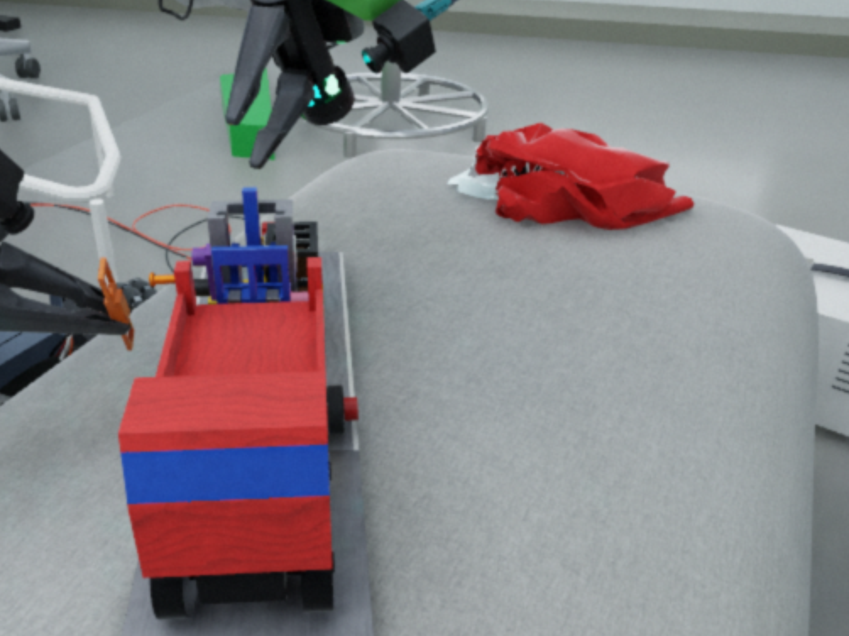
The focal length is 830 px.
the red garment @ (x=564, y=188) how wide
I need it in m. ~0.088 meters
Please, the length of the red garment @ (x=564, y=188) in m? ~0.199 meters
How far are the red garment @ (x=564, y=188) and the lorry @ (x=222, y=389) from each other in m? ~0.512 meters
